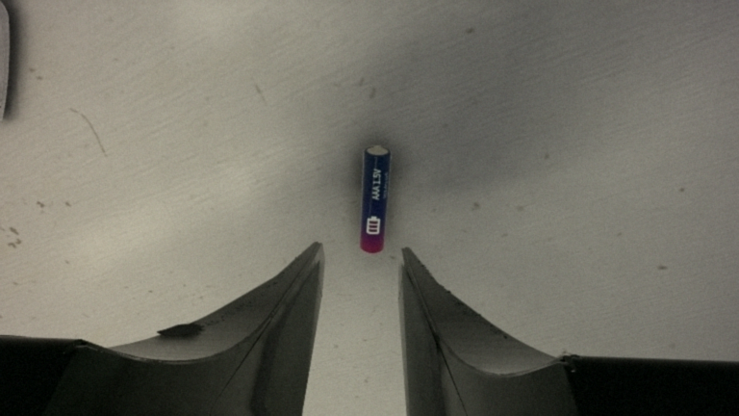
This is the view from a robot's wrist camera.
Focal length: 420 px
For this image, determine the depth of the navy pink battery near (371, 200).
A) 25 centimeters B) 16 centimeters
B
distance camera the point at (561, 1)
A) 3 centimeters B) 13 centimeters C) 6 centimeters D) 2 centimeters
B
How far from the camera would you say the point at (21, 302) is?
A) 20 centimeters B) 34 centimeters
A
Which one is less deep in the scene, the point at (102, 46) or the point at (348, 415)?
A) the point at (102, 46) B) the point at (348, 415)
A
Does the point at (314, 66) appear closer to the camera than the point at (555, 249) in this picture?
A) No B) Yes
B
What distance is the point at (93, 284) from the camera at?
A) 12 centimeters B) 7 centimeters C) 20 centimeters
C
